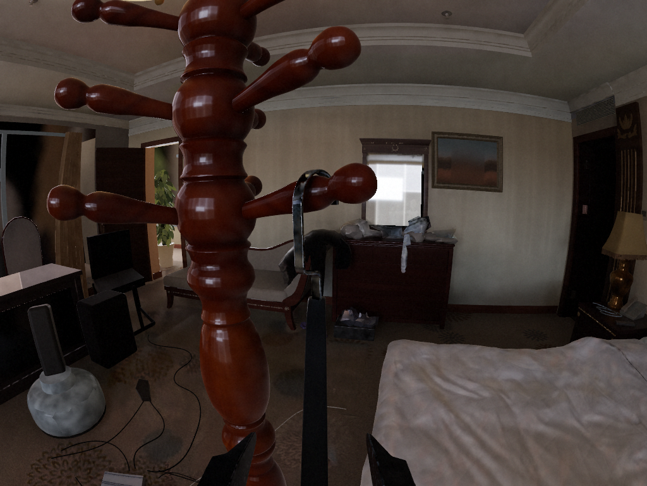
The surface at (230, 374) has a depth from the camera of 26.5 centimetres.
The black clothes hanger at (316, 421) has a depth from the camera of 14.7 centimetres.
The surface at (535, 369) has a depth from the camera of 109.0 centimetres.
The reddish-brown wooden clothes stand at (225, 273) has a depth from the camera of 25.1 centimetres.
The surface at (394, 420) has a depth from the camera of 90.6 centimetres.
The surface at (211, 330) has a depth from the camera of 26.7 centimetres.
